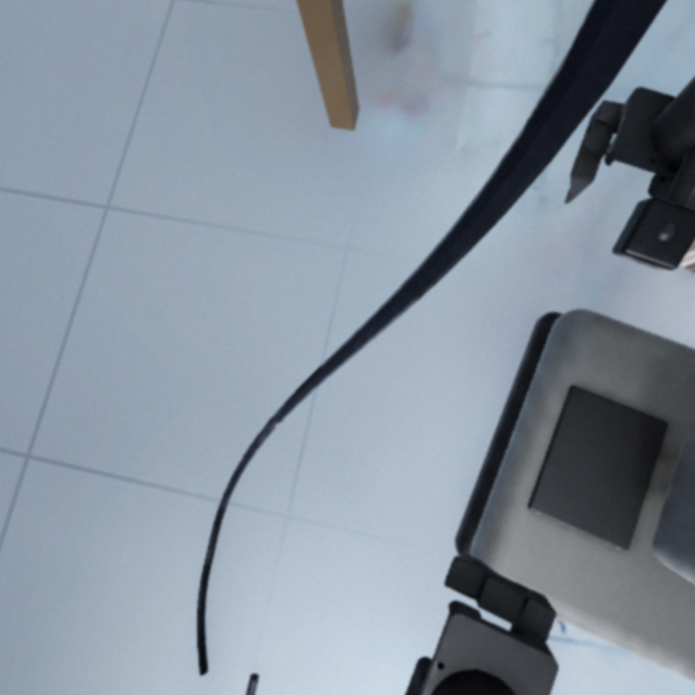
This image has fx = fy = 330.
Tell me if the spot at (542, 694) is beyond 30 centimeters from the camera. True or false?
False.

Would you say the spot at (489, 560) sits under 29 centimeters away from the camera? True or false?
False.

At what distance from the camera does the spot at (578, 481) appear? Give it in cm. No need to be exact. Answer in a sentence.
From where the picture was taken, the spot at (578, 481) is about 44 centimeters away.

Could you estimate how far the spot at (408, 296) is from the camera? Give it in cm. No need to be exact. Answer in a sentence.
The spot at (408, 296) lies at roughly 21 centimeters from the camera.

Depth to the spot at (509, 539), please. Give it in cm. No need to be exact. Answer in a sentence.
From where the picture was taken, the spot at (509, 539) is about 46 centimeters away.

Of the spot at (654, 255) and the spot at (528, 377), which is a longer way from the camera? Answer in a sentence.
Between the spot at (654, 255) and the spot at (528, 377), the object deeper in the scene is the spot at (528, 377).

